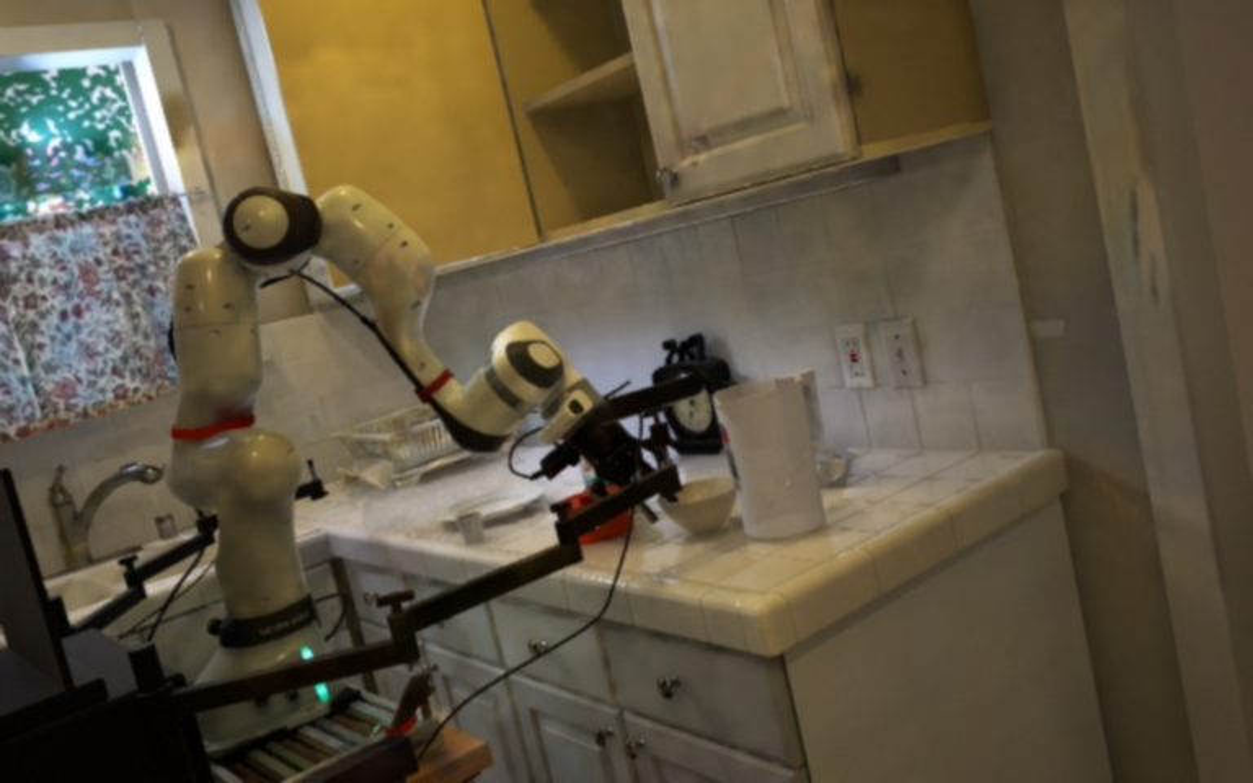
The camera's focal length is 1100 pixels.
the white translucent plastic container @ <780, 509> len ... 0.23 meters.
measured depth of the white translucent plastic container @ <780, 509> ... 1.50 meters.
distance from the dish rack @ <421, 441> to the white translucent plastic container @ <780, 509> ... 1.39 meters.
